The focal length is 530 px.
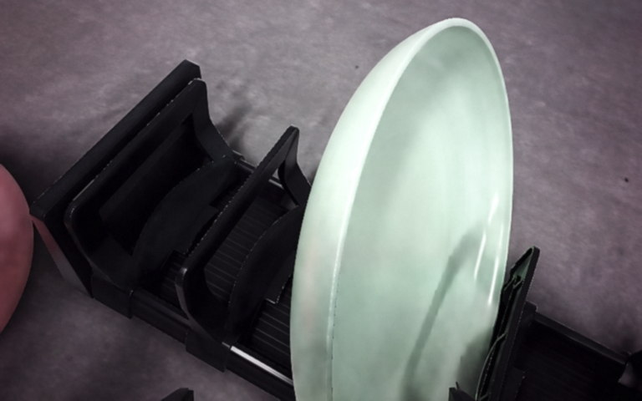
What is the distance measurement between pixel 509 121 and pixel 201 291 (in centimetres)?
17.6

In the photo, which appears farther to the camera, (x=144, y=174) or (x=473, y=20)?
(x=473, y=20)

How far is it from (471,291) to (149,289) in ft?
0.584

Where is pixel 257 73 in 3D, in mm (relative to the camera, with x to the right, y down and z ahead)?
(-48, -96, 402)

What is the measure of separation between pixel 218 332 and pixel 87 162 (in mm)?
102

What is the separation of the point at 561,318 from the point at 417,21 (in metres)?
0.277

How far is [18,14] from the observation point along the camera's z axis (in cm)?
39.6

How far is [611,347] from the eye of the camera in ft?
1.060

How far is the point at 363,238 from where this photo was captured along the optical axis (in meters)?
0.202

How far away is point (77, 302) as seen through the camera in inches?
11.29

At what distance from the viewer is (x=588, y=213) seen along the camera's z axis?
1.242ft

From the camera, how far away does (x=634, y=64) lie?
482 millimetres

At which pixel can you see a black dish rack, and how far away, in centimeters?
(179,206), 30.3 centimeters

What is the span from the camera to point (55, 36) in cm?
39.0

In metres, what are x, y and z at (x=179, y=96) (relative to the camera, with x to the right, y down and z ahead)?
(-0.074, -0.054, 0.276)

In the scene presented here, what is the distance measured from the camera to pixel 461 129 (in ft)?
0.891

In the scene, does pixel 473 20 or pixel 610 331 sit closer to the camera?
pixel 610 331

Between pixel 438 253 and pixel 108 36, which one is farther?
pixel 108 36
